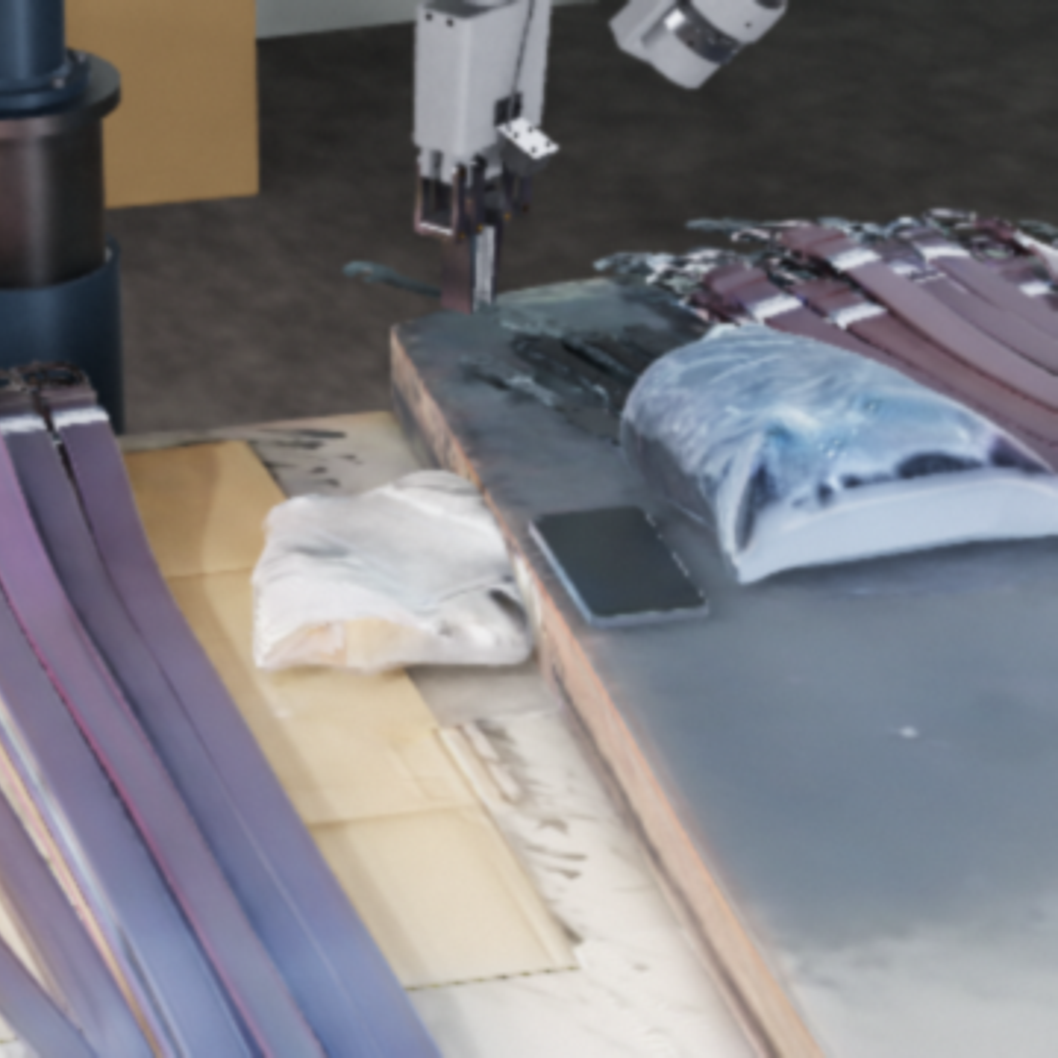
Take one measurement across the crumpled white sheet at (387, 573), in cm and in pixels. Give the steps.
Actual span ≈ 16.4 cm
Endpoints: (253, 585), (511, 563)
Span in the image = √((511 − 253)² + (585 − 563)²) = 259 px
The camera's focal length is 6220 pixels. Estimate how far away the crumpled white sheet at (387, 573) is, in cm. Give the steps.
Distance from the camera = focal length × actual span / span in the image = 6220 × 16.4 / 259 = 393.9 cm
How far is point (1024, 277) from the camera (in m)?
4.260
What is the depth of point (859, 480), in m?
3.860
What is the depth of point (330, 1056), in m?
3.393
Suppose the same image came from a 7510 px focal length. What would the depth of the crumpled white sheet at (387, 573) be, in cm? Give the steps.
Distance from the camera = focal length × actual span / span in the image = 7510 × 16.4 / 259 = 475.5 cm
